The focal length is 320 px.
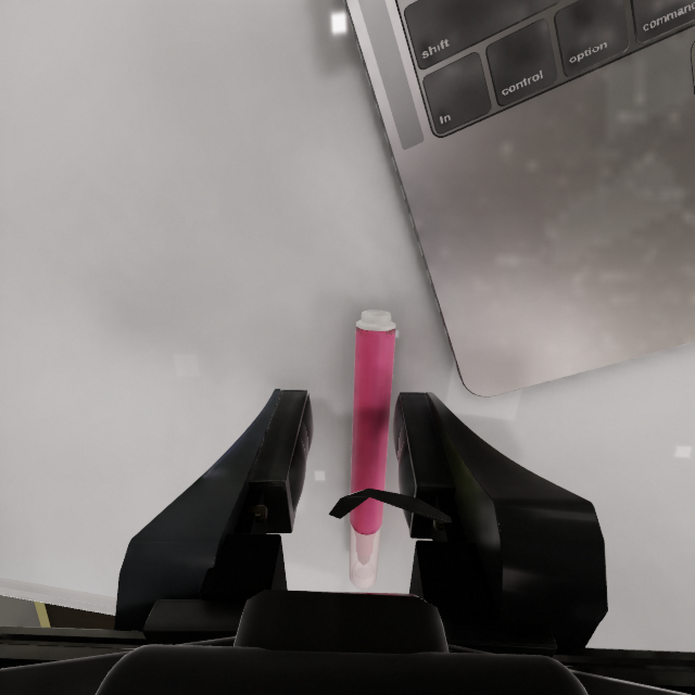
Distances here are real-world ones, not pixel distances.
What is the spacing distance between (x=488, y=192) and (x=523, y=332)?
0.157ft

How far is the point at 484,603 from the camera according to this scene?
5.6 centimetres

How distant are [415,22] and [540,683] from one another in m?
0.137

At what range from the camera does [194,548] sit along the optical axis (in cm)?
6.3

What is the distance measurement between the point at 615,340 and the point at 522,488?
7.9 cm

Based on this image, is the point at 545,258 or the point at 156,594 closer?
the point at 156,594

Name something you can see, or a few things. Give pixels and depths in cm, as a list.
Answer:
- pink pen (370, 376): 12.0 cm

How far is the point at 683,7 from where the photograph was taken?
0.085 m

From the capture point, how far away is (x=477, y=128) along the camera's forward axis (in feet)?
0.320

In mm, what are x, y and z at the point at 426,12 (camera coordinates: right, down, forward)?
(22, -95, 91)

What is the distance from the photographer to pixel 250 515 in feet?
0.247

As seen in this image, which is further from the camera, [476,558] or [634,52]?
[634,52]

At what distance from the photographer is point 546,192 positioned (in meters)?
0.100

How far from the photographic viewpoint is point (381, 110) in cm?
9.9

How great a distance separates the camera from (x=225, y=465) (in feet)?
0.276

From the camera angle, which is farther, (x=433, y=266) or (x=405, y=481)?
(x=433, y=266)

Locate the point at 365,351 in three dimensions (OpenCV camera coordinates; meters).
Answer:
(0.007, 0.001, 0.118)

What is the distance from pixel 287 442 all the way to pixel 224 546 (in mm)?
32
